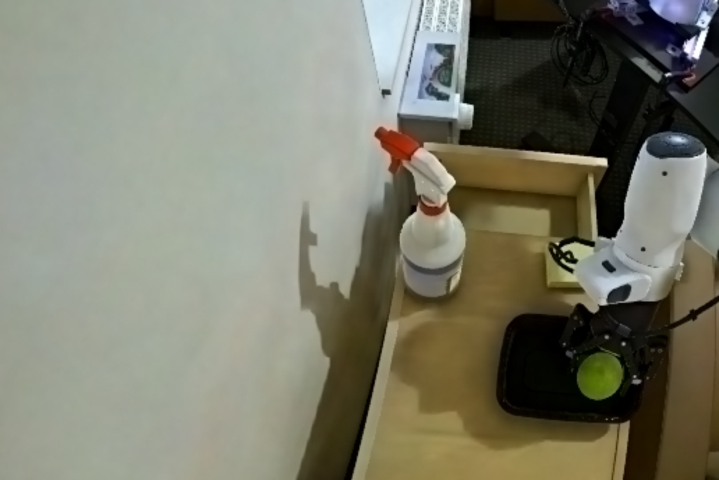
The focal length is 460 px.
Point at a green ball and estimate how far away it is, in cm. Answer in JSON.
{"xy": [599, 377], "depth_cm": 48.1}
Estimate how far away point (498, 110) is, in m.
1.726
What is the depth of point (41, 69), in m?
0.198
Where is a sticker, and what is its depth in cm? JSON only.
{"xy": [439, 81], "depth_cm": 106.2}
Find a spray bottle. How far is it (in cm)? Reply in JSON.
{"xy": [434, 281], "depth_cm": 58.4}
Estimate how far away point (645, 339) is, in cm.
43.7
